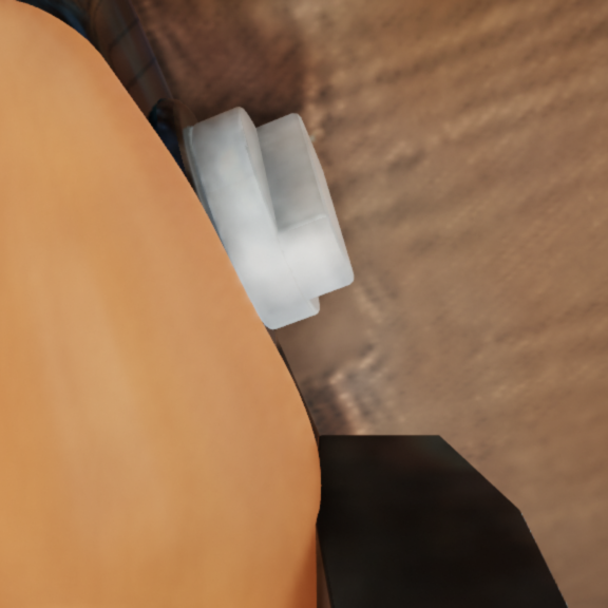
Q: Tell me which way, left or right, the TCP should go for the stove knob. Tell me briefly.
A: Looks like right.
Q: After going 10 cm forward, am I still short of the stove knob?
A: No.
